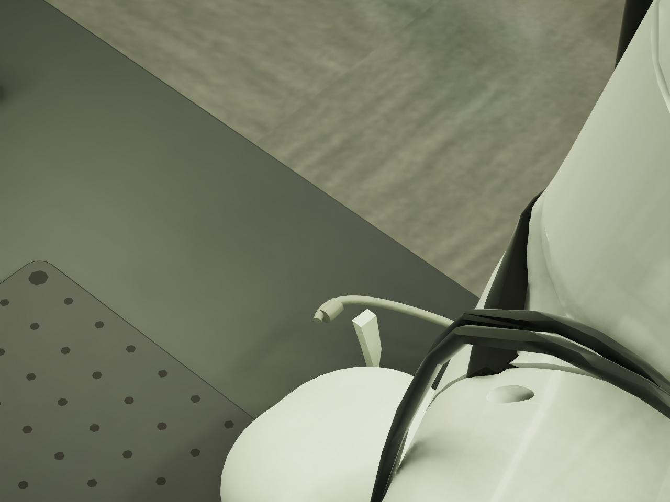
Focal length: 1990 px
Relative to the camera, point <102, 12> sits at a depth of 2.41 m.
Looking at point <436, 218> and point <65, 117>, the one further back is point <436, 218>.
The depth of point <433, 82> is 2.33 m.
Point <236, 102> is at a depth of 2.31 m.
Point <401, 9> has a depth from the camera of 2.42 m.
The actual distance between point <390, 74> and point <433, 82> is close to 0.05 m.
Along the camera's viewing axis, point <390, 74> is 2.34 m out.
